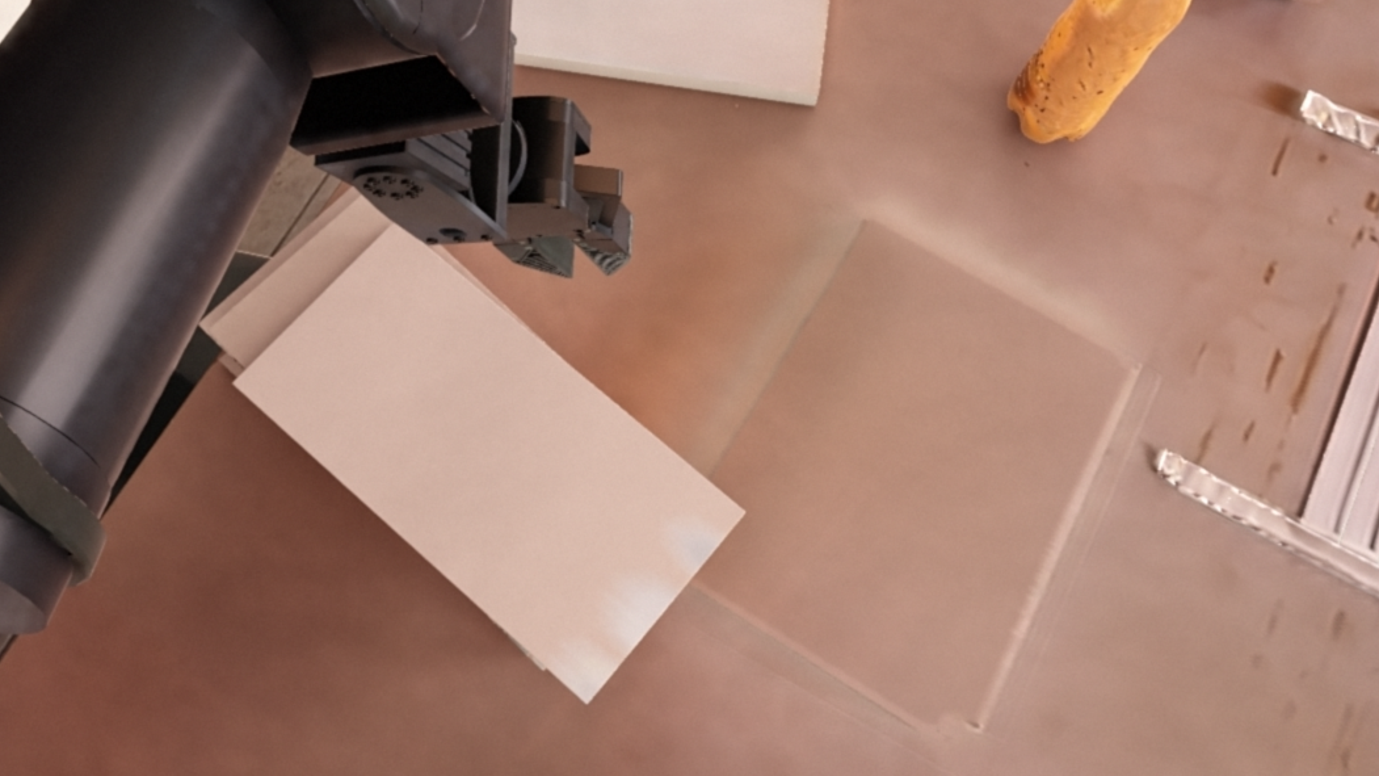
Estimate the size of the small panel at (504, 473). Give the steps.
Physical size ≈ 29.6 cm
Edges: (307, 308), (666, 608)
Apparent size = √((666 − 307)² + (608 − 308)²) = 468 px
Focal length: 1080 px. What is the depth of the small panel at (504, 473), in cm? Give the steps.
Distance = focal length × physical size ÷ apparent size = 1080 × 29.6 ÷ 468 = 68.3 cm
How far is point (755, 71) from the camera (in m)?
0.819
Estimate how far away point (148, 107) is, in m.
0.269
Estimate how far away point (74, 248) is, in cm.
24.7
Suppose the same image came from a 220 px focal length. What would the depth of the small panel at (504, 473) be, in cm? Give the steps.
Distance = focal length × physical size ÷ apparent size = 220 × 29.6 ÷ 468 = 13.9 cm
